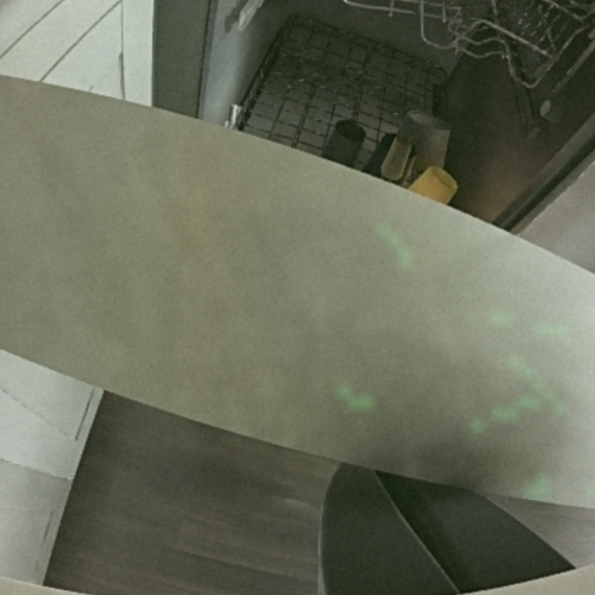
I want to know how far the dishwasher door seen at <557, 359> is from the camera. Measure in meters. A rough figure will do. roughly 0.09 meters
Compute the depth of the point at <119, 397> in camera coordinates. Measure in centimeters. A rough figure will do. roughly 78 centimeters
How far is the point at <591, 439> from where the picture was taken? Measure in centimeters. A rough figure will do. roughly 10 centimeters
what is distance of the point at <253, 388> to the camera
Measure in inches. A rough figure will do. roughly 3 inches
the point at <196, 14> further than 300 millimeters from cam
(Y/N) Y
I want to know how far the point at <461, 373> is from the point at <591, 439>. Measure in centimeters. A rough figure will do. roughly 4 centimeters
